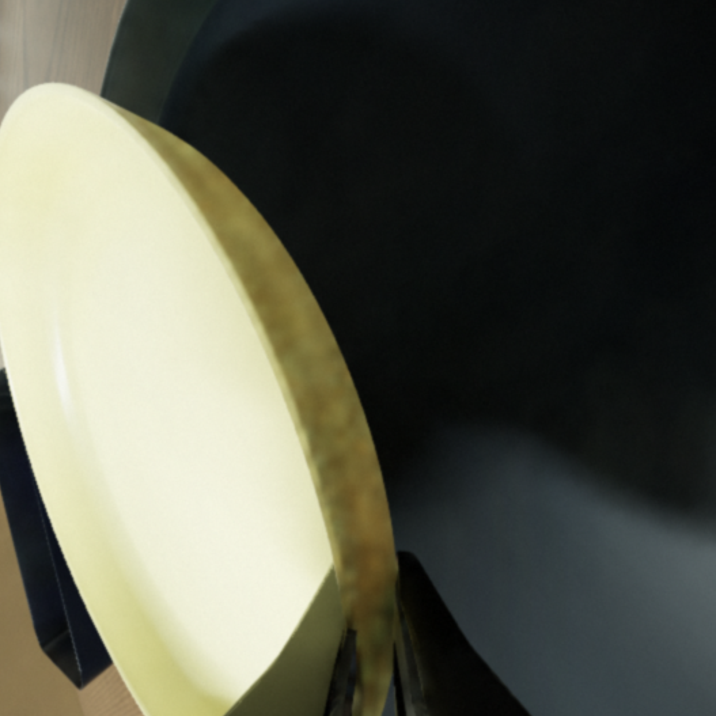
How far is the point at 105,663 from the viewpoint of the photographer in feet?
1.310

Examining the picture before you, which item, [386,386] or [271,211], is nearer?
[386,386]

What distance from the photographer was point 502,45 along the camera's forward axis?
0.371ft

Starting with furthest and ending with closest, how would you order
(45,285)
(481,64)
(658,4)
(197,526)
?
(45,285), (197,526), (481,64), (658,4)

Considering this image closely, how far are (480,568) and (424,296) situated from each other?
0.272 feet

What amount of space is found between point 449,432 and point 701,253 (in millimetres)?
79

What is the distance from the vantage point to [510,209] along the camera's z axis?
4.72 inches

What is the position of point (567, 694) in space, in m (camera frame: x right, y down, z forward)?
(0.057, 0.091, 0.137)

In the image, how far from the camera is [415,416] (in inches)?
6.11

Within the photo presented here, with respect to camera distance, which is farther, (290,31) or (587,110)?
(290,31)

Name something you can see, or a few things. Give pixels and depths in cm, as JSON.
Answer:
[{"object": "yellow plate", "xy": [247, 417], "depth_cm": 11.0}]

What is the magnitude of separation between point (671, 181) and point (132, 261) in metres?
0.129

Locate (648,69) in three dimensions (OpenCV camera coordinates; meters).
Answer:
(0.058, -0.058, 0.094)

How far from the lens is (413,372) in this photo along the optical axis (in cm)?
15.2

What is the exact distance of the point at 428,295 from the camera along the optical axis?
14.2 centimetres

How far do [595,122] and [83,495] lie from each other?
0.715ft

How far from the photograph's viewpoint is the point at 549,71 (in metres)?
0.107

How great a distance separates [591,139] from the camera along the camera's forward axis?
0.341 ft
